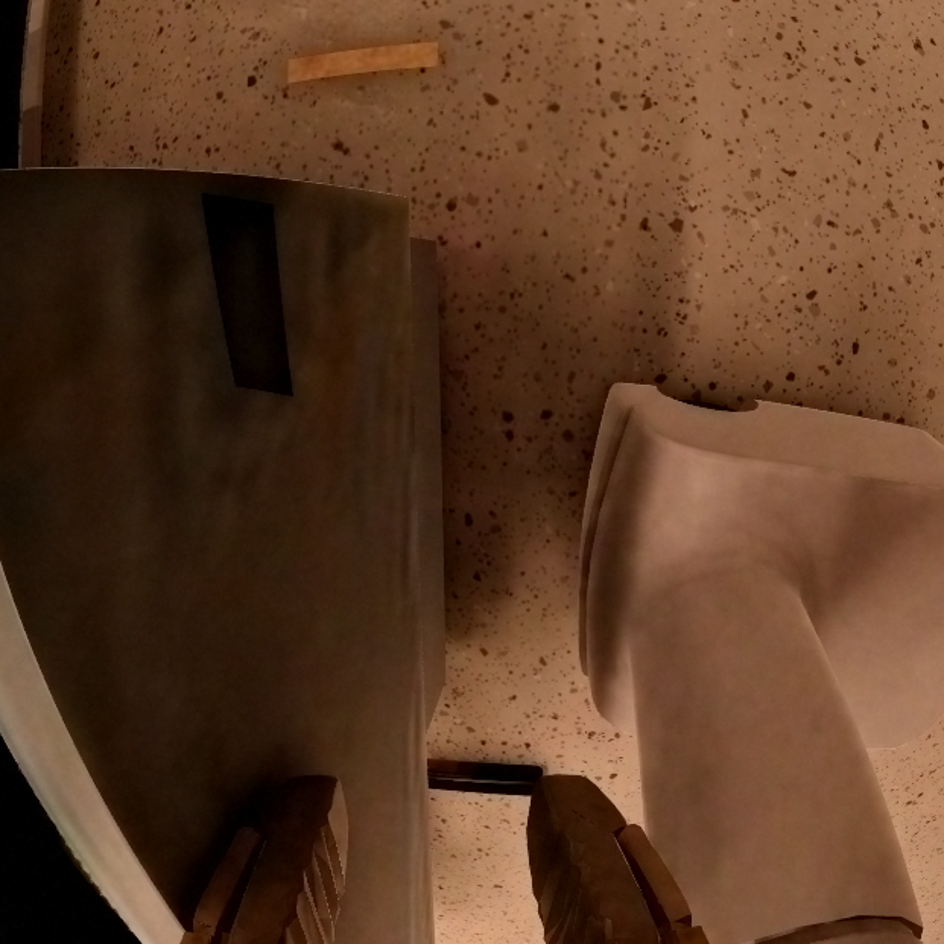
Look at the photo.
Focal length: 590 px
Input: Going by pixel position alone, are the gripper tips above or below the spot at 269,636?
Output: Below
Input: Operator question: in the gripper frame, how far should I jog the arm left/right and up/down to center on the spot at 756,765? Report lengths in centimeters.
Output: Right 18.1 cm, down 14.4 cm
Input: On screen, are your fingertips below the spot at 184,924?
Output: No
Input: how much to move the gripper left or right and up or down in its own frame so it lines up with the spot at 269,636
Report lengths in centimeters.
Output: Left 3.2 cm, up 3.9 cm
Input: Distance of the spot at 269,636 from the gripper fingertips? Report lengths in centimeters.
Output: 5.1 cm
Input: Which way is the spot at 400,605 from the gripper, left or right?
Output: Left
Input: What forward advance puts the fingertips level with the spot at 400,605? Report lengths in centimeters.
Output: 8.6 cm
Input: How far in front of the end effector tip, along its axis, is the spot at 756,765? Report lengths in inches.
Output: 4.7 in
